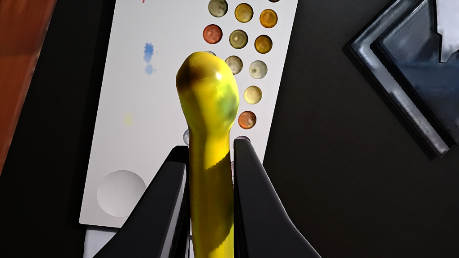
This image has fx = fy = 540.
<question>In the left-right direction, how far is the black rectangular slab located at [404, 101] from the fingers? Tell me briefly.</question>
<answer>106 millimetres right to line up with the black rectangular slab located at [404, 101].</answer>
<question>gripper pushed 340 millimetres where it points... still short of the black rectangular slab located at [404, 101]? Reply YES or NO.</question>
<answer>NO</answer>
